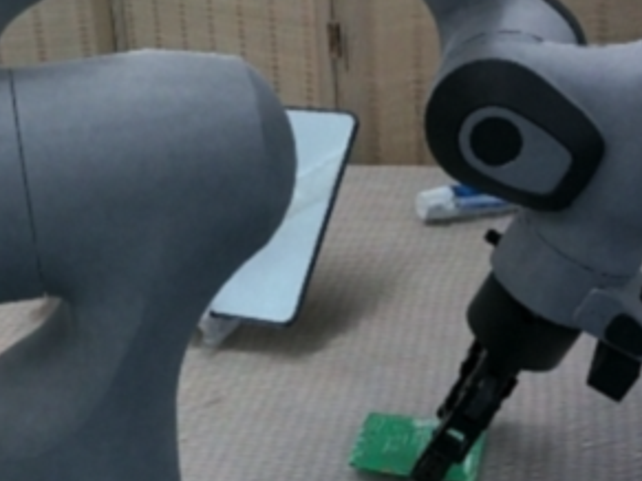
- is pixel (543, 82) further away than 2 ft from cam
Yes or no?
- yes
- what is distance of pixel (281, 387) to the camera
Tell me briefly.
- Around 3.6 ft.
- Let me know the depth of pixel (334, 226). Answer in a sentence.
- I'd say 4.7 ft.
